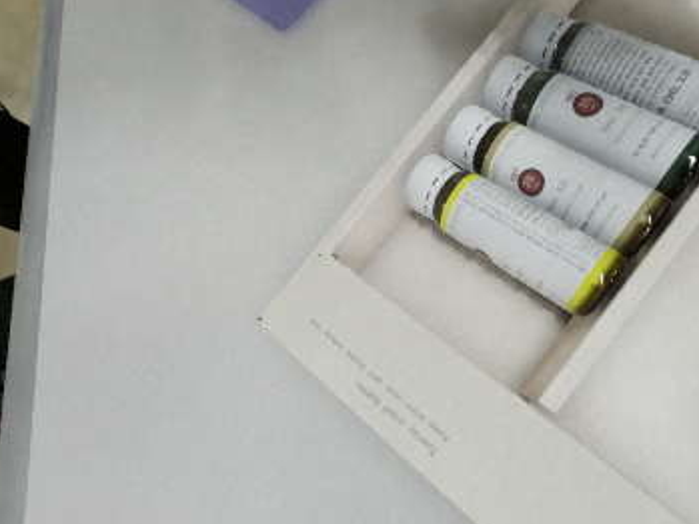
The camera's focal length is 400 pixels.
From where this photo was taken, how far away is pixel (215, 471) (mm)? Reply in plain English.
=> It's about 166 mm away.
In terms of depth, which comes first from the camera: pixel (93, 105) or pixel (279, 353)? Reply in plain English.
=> Pixel (279, 353).
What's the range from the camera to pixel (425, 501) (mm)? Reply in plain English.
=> Depth: 129 mm.
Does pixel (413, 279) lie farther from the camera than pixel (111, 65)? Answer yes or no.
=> No.
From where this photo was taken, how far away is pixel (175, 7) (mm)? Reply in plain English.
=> I'd estimate 284 mm.
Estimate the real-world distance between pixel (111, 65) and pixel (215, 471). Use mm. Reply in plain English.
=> That's roughly 252 mm.
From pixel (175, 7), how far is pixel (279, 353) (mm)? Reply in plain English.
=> 233 mm
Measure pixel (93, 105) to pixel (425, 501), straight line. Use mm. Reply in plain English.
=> About 288 mm apart.
